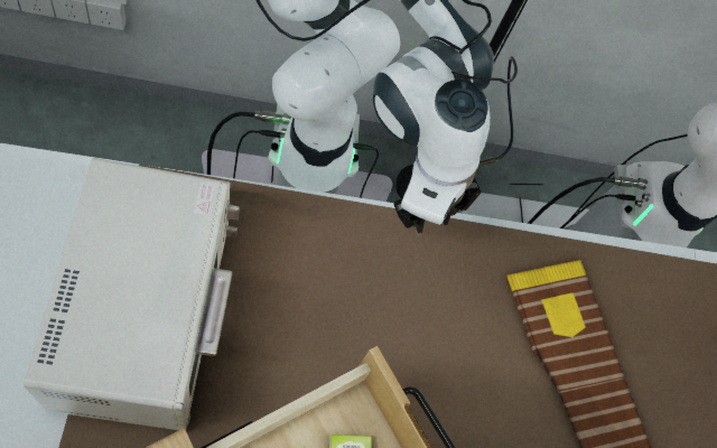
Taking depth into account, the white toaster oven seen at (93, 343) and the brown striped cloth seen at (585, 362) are 0.8 meters apart.
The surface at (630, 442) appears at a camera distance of 1.4 meters.
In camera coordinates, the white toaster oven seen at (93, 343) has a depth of 1.1 meters.
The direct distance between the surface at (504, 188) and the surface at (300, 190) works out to 1.1 meters.
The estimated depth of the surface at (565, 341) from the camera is 1.4 meters.
